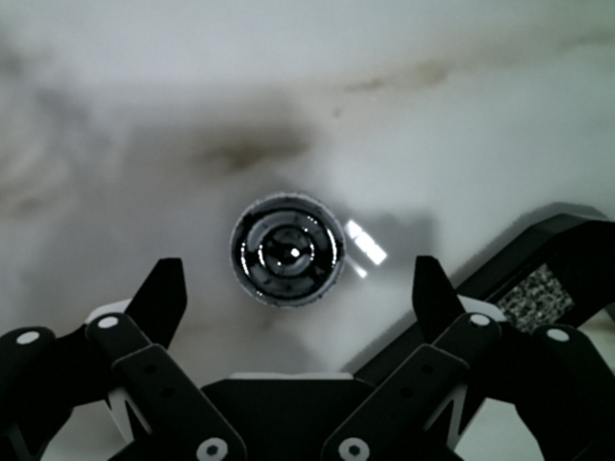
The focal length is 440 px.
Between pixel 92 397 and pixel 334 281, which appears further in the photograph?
pixel 334 281

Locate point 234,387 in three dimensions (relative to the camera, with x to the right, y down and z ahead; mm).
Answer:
(-17, 36, 100)

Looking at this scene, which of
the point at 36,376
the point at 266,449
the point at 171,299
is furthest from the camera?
the point at 171,299

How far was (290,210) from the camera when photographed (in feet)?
0.608

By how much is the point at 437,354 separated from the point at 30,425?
0.107 m

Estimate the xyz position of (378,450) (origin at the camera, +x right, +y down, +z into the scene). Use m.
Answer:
(0.013, 0.039, 0.078)

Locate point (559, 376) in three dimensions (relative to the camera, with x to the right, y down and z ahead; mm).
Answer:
(59, 34, 101)

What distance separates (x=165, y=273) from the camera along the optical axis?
0.148 m

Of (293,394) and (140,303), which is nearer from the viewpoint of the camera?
(293,394)

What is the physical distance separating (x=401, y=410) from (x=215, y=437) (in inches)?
1.41

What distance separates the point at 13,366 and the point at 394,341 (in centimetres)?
15.4

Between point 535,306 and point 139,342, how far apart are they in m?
0.161

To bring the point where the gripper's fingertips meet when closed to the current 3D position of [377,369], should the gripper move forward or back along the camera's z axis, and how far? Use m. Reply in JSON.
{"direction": "forward", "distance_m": 0.023}

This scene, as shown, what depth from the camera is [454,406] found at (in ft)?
0.323

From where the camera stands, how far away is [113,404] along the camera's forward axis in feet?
0.368

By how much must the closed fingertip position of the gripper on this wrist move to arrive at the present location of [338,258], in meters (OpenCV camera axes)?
(0.017, -0.001, 0.013)

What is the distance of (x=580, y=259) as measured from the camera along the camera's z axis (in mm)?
184

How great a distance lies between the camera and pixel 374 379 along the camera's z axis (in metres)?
0.194

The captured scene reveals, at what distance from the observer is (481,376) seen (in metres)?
0.117

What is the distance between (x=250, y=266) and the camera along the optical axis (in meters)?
0.190

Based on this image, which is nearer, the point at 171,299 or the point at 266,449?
the point at 266,449

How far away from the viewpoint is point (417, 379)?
93 millimetres

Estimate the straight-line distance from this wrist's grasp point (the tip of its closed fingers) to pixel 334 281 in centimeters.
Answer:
2.4

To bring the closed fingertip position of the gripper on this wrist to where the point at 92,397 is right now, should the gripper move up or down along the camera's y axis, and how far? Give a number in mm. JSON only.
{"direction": "down", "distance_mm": 33}

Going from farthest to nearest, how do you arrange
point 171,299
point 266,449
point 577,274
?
1. point 577,274
2. point 171,299
3. point 266,449

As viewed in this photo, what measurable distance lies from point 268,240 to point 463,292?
0.299ft
